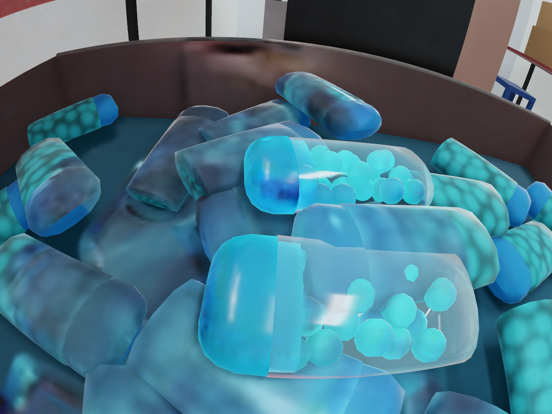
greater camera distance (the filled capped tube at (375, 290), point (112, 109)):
point (112, 109)
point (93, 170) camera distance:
0.154 m
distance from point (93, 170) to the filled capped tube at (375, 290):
0.175 m
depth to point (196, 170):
0.102 m
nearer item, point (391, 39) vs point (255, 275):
point (255, 275)
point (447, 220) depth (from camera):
0.081 m
